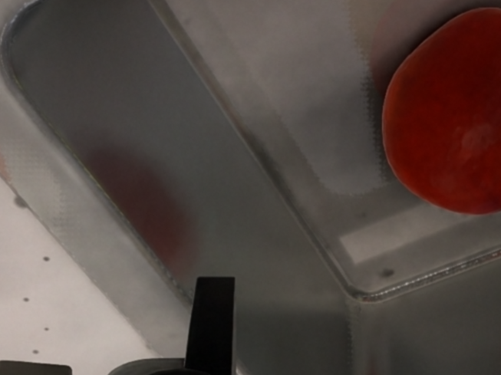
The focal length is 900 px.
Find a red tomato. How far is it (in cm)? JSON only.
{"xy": [486, 128], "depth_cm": 20.2}
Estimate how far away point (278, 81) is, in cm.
23.7
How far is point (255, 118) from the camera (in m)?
0.244
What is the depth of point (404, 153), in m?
0.214
